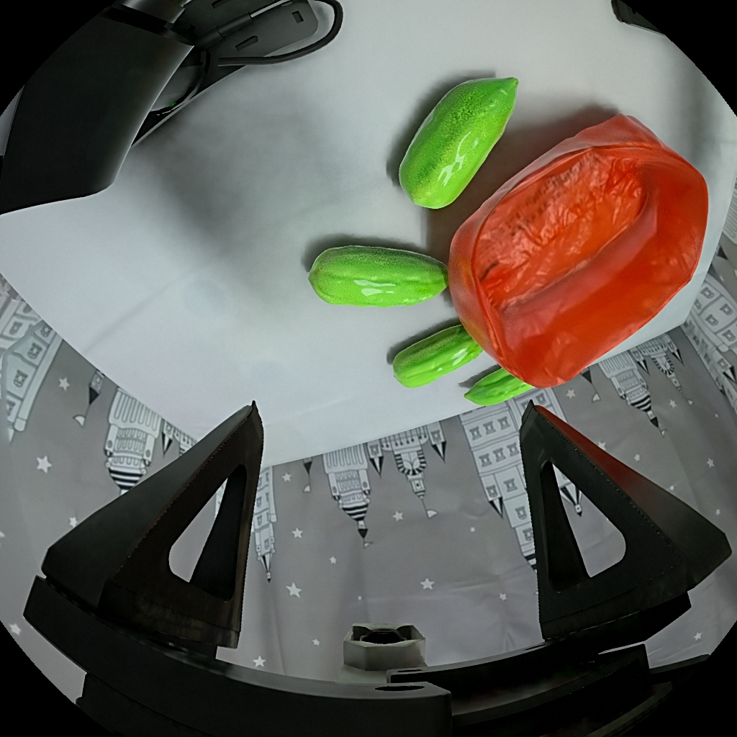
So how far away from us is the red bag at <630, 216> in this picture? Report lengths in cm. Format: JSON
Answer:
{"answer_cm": 23.5}
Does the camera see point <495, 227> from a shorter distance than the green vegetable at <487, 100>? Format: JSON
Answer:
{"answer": false}
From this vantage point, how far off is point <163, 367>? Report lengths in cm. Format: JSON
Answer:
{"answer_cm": 32.4}
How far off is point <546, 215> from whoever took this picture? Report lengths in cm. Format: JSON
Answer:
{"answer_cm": 24.0}
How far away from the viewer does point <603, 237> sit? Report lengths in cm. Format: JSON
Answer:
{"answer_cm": 25.9}
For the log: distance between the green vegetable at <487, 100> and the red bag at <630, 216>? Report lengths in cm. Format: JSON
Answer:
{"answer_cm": 25.4}
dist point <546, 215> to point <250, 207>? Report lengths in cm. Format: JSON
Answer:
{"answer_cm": 27.1}
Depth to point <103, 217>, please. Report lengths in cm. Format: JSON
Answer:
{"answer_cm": 17.3}
